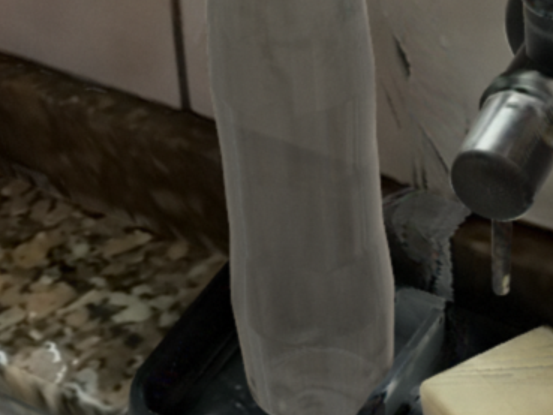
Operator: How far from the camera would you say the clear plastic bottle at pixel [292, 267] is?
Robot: 61.2 cm.
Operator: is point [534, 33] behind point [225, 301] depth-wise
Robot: No.
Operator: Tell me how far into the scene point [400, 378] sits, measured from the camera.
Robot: 66.4 cm.
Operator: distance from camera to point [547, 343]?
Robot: 64.5 cm.
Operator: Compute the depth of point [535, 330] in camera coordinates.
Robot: 65.0 cm.
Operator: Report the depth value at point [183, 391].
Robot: 68.4 cm.
